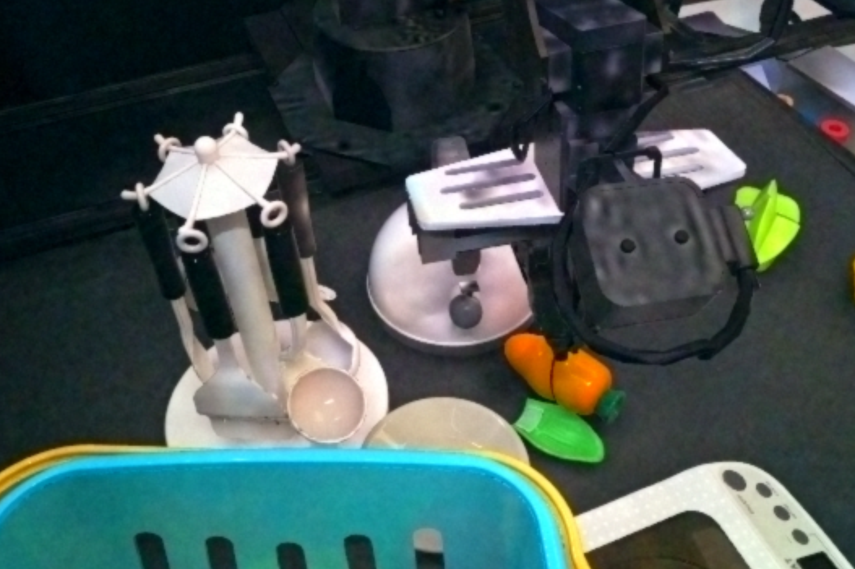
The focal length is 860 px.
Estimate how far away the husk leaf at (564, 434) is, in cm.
52.3
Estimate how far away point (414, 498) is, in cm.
37.4
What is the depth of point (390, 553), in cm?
39.5
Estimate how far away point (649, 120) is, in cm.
75.6
